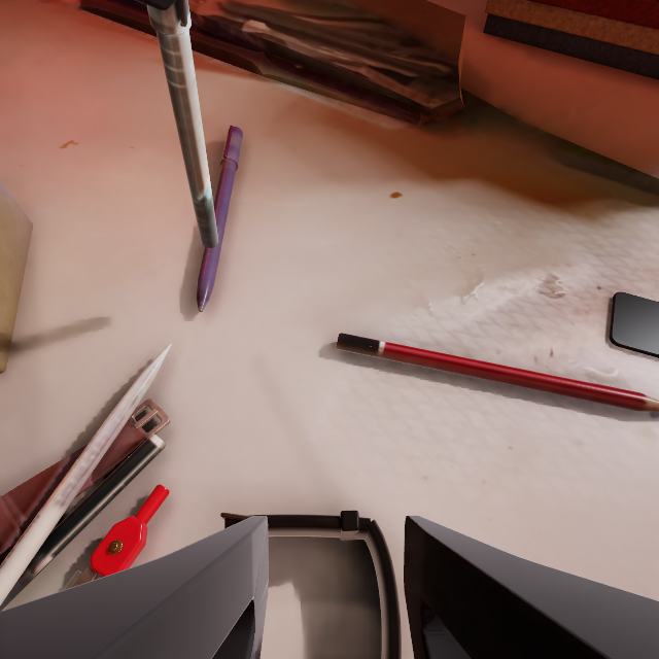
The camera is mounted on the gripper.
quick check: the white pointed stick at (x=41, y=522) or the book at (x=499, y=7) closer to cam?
Weighing the white pointed stick at (x=41, y=522) against the book at (x=499, y=7) for camera distance, the nearer is the white pointed stick.
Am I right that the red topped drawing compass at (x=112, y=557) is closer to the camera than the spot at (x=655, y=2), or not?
yes
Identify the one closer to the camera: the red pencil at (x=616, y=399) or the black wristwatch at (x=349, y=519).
Of the red pencil at (x=616, y=399) and the black wristwatch at (x=349, y=519), the shallower in depth is the black wristwatch.
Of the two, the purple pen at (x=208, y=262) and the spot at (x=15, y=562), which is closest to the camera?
When the purple pen at (x=208, y=262) and the spot at (x=15, y=562) are compared by distance to the camera, the closer is the spot at (x=15, y=562).
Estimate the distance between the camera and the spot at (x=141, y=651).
Looking through the camera, the spot at (x=141, y=651) is about 3.1 cm away.
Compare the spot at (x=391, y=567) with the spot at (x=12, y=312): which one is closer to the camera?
For the spot at (x=391, y=567) versus the spot at (x=12, y=312), closer to the camera is the spot at (x=391, y=567).
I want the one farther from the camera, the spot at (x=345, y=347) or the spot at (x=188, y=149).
Of the spot at (x=345, y=347) and the spot at (x=188, y=149), the one with the larger depth is the spot at (x=345, y=347).
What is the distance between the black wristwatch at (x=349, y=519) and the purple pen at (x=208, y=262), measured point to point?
The purple pen at (x=208, y=262) lies at a distance from the black wristwatch at (x=349, y=519) of about 15.9 cm.
